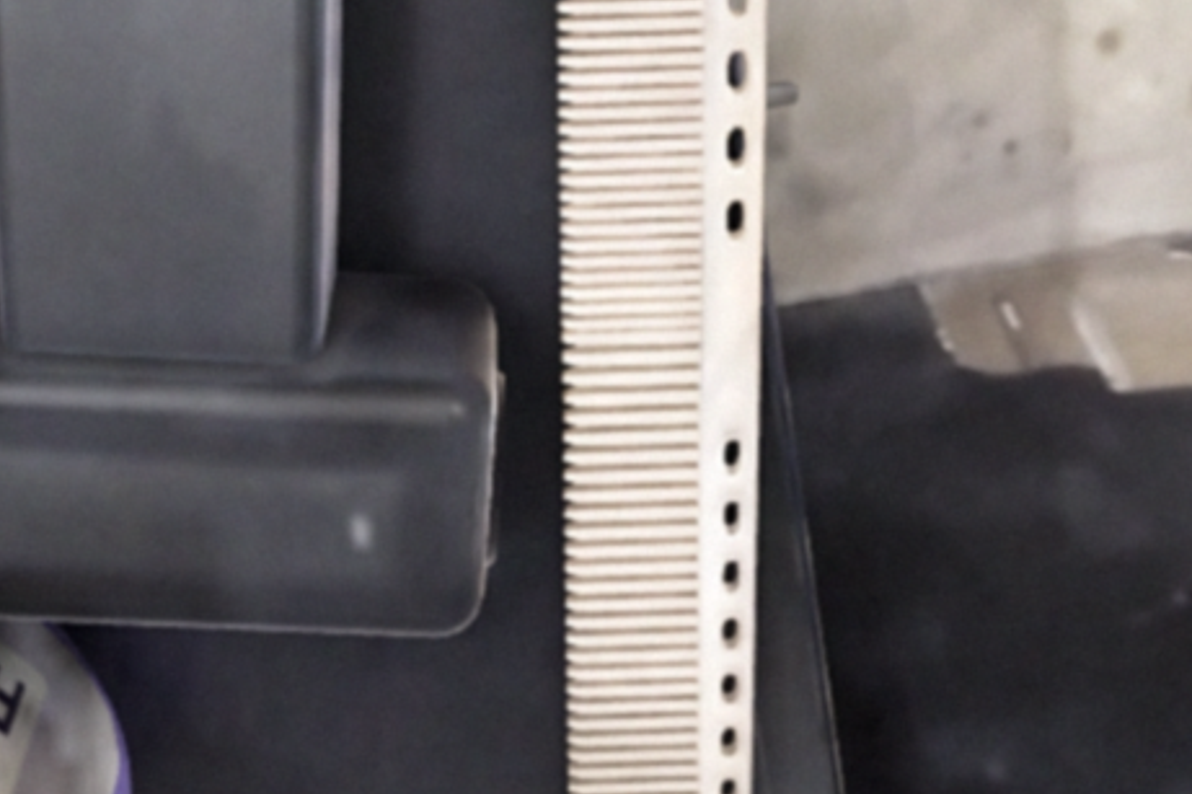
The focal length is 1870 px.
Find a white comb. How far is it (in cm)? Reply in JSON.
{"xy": [655, 764], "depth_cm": 28.7}
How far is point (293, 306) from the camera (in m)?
0.217
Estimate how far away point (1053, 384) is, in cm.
101.2
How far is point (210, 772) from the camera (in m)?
0.289
